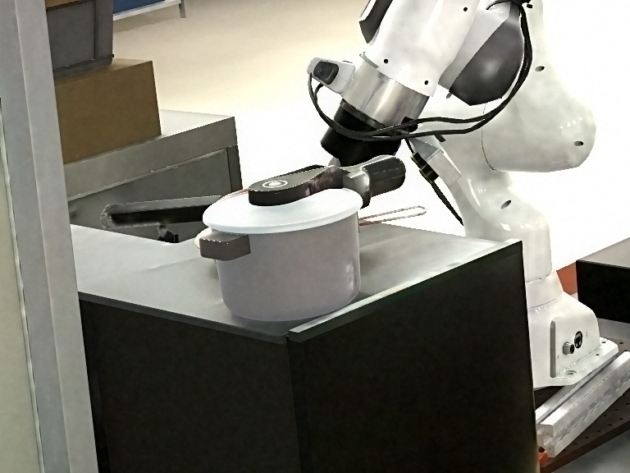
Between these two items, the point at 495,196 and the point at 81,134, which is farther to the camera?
the point at 81,134

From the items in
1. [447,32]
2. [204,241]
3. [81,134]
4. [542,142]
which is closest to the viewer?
[204,241]

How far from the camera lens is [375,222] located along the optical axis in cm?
196.1

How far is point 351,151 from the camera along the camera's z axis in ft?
7.281

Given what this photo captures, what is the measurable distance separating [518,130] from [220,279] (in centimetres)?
95.3

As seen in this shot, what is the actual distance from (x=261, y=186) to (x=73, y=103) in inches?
56.39

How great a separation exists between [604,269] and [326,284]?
5.034 ft

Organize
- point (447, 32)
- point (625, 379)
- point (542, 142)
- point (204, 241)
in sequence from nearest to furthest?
point (204, 241)
point (447, 32)
point (542, 142)
point (625, 379)

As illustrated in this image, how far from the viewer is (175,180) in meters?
3.333

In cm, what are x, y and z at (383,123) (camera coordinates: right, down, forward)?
(7.1, -11.7, 220.7)

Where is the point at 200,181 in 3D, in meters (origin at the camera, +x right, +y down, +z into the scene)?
(-0.182, -0.087, 3.372)

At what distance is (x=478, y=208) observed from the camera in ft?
8.990

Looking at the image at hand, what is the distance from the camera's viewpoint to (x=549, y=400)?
2.771m

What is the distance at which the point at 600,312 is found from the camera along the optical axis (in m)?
3.268

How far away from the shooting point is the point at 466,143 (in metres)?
2.722

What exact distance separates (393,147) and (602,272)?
3.550 feet

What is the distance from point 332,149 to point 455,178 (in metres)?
0.133

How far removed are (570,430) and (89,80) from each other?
948 mm

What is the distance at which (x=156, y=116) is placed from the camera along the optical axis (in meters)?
3.302

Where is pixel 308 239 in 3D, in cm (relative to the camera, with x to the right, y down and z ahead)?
(-0.6, 0.2, 175.1)

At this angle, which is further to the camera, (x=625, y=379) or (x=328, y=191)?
(x=625, y=379)

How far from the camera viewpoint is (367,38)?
7.500 feet
